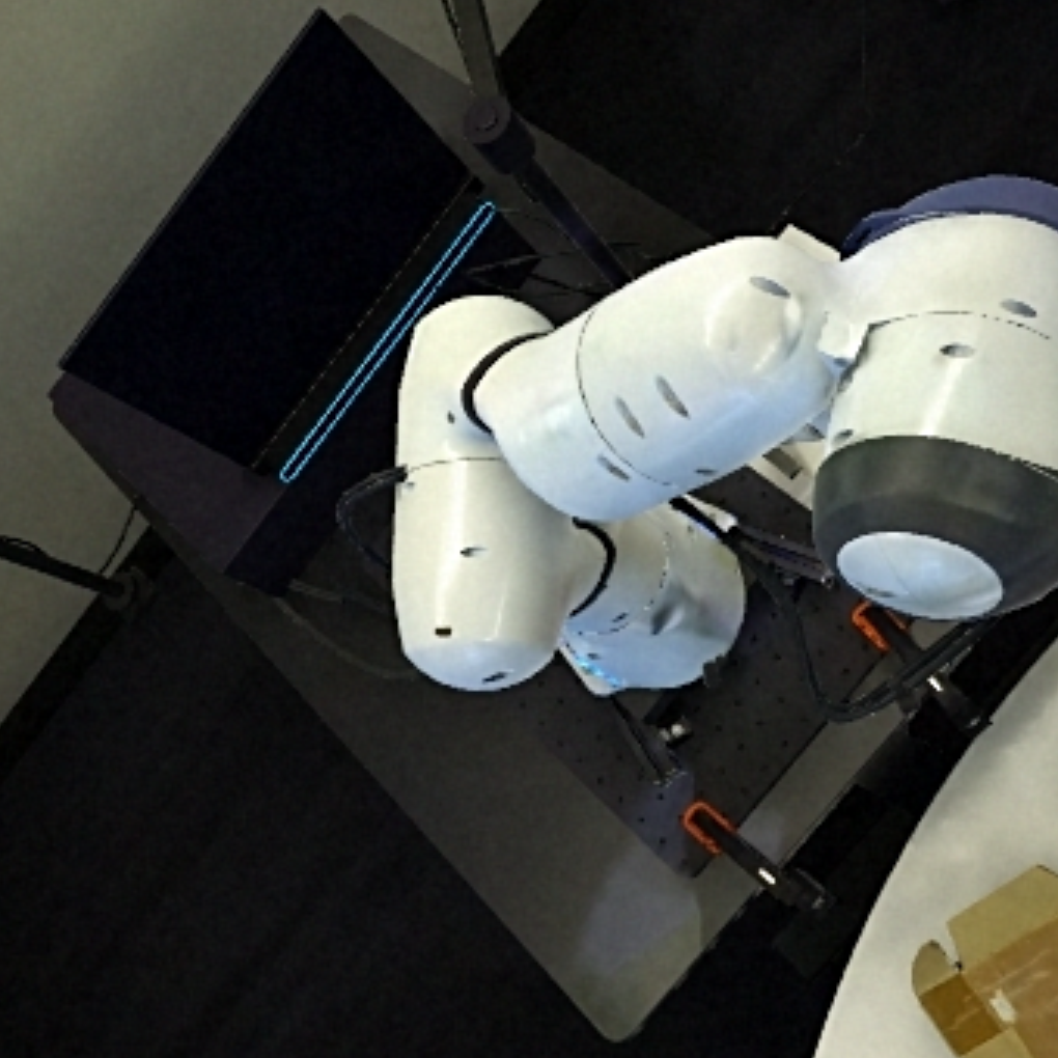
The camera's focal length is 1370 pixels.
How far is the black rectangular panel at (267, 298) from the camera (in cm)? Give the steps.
True size ≈ 35.3 cm
Opposite edges: (172, 429), (410, 103)
Apparent size = sqrt((410 - 172)^2 + (429 - 103)^2) = 404 px
Distance from the camera = focal length * true size / apparent size = 1370 * 35.3 / 404 = 119.7 cm
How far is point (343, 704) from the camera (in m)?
1.349
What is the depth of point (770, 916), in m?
1.961
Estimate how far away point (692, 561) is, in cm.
105.4
